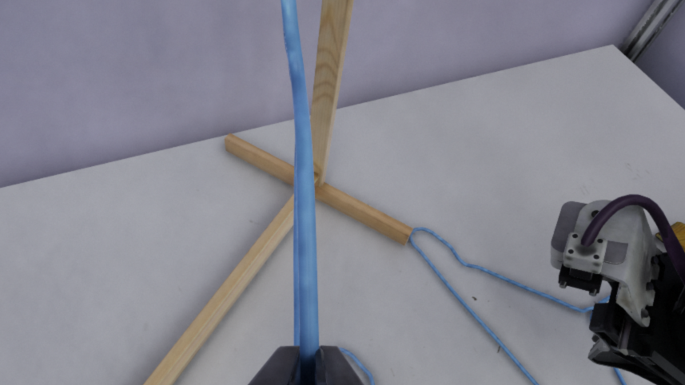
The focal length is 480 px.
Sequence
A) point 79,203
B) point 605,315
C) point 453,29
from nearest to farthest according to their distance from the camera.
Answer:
point 605,315, point 79,203, point 453,29

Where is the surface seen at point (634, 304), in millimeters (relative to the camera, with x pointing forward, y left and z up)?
(300, -179, -69)

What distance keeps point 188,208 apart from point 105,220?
0.321 feet

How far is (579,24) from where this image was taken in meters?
0.802

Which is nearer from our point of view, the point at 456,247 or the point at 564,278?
the point at 564,278

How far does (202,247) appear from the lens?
1.821ft

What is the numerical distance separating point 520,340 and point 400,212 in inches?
7.98

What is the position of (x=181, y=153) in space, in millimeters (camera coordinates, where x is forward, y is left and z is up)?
(632, 218, 52)

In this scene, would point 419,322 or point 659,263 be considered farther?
point 419,322

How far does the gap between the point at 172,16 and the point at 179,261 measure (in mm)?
270

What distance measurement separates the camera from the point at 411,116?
0.721m

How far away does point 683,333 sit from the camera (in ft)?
1.017

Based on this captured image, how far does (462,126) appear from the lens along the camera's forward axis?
719mm

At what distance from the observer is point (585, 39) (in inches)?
33.23

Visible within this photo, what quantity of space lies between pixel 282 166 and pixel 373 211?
0.130 metres

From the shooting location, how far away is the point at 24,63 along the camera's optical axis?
0.473 meters

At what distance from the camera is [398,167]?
660mm
